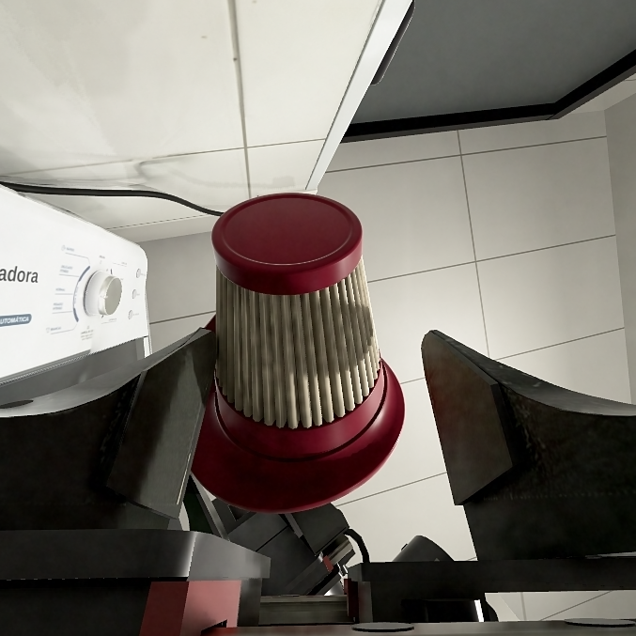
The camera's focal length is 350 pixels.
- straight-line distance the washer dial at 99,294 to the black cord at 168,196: 173 mm.
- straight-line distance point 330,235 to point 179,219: 724 mm.
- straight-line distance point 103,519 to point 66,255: 404 mm.
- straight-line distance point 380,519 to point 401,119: 1139 mm.
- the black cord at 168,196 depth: 528 mm.
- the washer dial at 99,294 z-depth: 459 mm.
